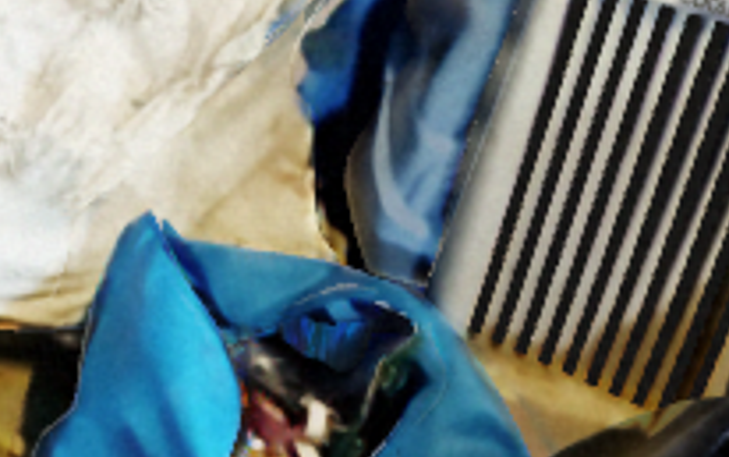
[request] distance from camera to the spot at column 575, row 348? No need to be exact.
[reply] 6 ft
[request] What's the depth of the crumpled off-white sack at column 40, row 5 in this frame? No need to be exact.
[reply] 6 ft
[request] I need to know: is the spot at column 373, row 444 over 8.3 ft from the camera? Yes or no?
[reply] No
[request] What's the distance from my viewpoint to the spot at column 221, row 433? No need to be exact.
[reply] 6 ft
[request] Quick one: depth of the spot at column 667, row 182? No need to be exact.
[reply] 6 ft
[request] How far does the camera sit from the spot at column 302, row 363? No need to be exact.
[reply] 6 ft
